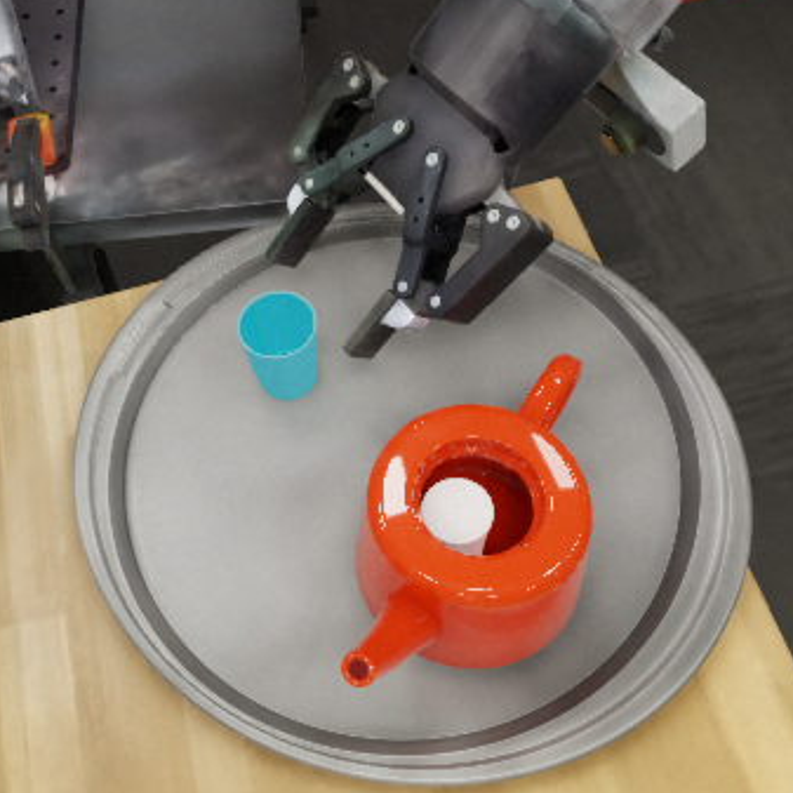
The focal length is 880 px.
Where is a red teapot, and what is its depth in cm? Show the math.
Position in the image: (490, 624)
Edges: (362, 509), (590, 534)
Apparent size = sqrt((590 - 362)^2 + (534 - 509)^2) = 229 px
Actual size ≈ 9.3 cm
Depth = focal length * actual size / apparent size = 880 * 9.3 / 229 = 35.7 cm
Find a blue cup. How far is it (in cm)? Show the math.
Position in the image: (276, 316)
Edges: (277, 292), (277, 397)
Apparent size = 397 - 292 = 105 px
Actual size ≈ 5.7 cm
Depth = focal length * actual size / apparent size = 880 * 5.7 / 105 = 47.8 cm
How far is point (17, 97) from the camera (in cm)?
57.8
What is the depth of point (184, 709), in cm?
43.3
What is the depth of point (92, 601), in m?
0.464
